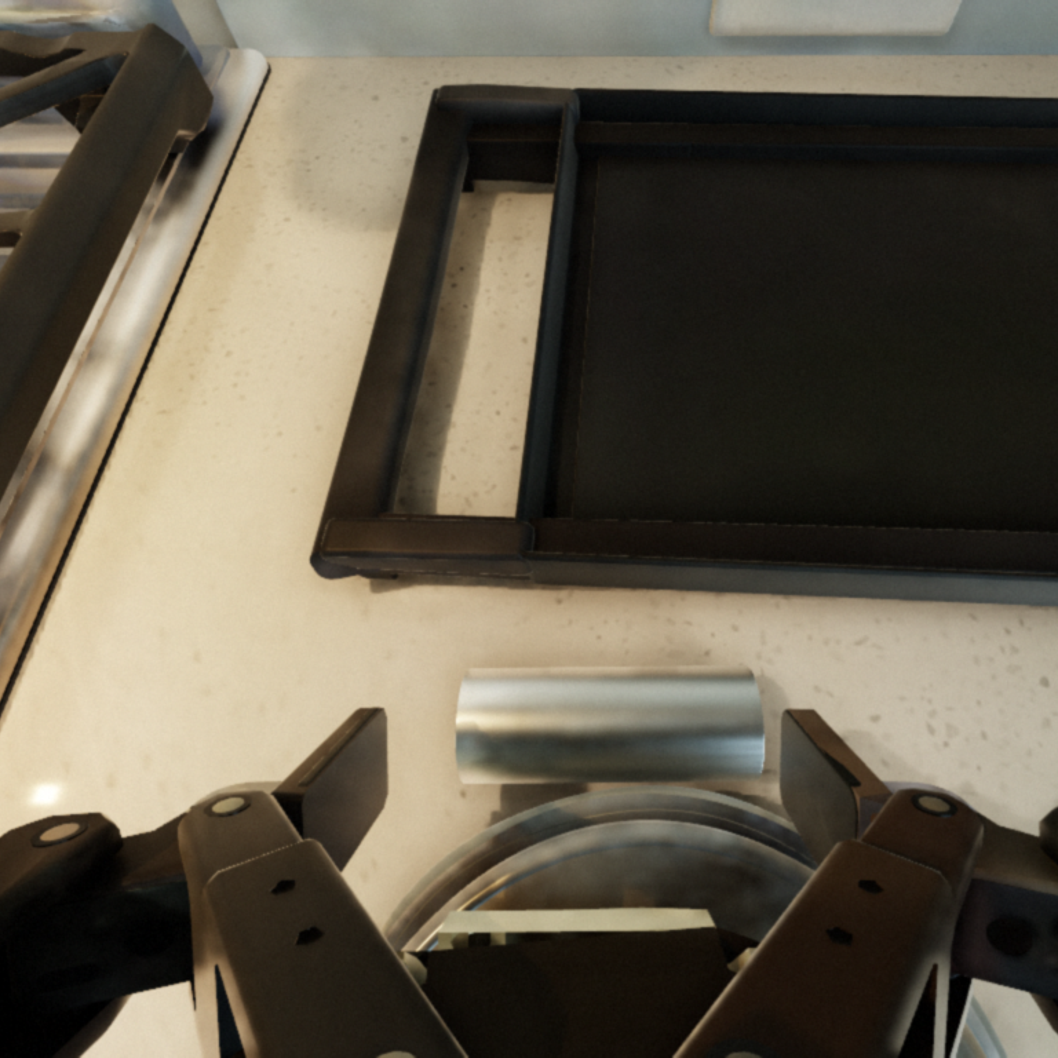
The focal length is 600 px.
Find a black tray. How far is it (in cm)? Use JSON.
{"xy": [996, 411], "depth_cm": 21.0}
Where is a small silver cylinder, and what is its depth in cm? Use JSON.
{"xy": [609, 719], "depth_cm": 15.5}
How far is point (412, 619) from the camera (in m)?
0.199
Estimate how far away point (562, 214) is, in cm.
23.8
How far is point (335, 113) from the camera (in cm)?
31.4
